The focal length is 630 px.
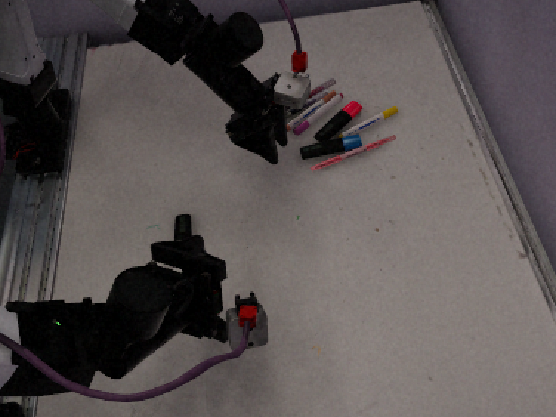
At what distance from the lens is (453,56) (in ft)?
3.94

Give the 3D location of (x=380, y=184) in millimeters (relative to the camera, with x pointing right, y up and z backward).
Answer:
(169, 40, -1010)

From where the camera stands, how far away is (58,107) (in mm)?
1191

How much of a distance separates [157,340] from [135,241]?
36.4cm

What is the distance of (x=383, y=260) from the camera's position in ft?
3.02

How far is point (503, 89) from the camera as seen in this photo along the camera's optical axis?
1006 millimetres

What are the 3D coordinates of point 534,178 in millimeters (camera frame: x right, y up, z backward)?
(395, 46, -928)

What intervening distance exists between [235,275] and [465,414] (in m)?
0.38

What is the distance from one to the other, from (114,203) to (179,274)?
0.39 metres

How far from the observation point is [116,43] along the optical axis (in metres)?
1.34

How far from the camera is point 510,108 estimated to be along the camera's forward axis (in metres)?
0.98

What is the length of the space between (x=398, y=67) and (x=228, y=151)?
36.8cm

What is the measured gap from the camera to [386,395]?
31.31 inches

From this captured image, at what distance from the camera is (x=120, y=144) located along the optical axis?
1.14 metres

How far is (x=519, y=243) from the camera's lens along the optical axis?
906mm

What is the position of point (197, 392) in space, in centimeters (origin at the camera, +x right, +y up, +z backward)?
(-10.4, -24.2, -83.5)
